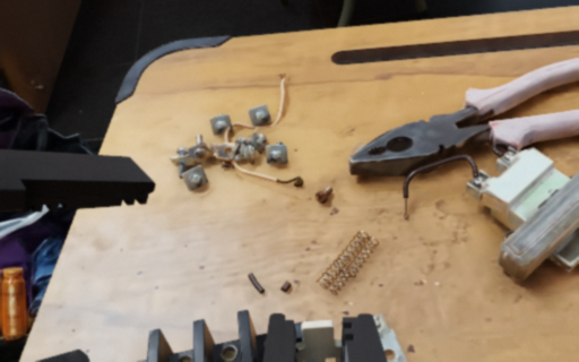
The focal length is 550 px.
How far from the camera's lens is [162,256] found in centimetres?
30.2

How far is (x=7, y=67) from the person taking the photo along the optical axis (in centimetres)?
141.7

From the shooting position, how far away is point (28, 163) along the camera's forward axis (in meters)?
0.141

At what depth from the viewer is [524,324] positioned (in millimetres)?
249

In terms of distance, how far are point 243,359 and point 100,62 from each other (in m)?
1.709

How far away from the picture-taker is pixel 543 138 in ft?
1.041

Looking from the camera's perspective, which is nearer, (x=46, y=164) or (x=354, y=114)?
(x=46, y=164)

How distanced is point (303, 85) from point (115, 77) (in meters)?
1.411

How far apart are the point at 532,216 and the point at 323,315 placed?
0.357 feet

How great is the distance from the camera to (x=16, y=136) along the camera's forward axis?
111.4 centimetres

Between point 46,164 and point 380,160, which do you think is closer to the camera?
point 46,164

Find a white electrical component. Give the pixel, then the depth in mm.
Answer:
(539, 195), 268 mm

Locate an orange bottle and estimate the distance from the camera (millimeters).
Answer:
[9, 299], 928 millimeters

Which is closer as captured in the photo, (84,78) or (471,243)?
(471,243)

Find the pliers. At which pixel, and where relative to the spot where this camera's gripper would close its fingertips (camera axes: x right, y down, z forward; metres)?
[422, 137], offset (0.069, -0.064, 0.183)

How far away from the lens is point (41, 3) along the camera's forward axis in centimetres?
168.5

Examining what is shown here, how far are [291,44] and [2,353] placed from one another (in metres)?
0.877

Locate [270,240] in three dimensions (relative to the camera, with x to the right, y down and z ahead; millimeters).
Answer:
(-10, 32, 300)

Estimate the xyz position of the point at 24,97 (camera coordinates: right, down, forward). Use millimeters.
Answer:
(-713, -224, 1481)

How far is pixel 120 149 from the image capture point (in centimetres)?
36.8

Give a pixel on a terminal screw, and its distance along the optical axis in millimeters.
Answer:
(195, 179), 327 millimeters
